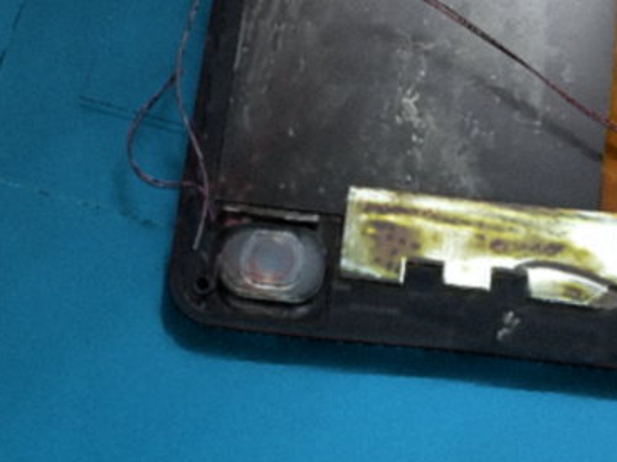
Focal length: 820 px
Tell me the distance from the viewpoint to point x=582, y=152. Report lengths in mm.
173
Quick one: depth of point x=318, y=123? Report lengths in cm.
17.6
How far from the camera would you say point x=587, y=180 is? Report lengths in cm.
17.2
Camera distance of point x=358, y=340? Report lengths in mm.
166
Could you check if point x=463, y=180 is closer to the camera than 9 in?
yes
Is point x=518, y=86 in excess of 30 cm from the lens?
no
